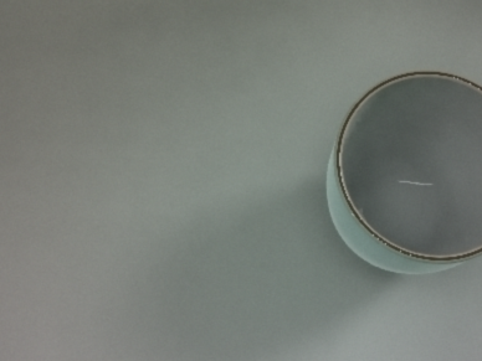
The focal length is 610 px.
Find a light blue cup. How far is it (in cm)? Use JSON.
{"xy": [461, 150], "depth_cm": 26.3}
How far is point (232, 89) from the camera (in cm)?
29.7
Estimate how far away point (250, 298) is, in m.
0.276
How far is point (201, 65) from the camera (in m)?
0.299
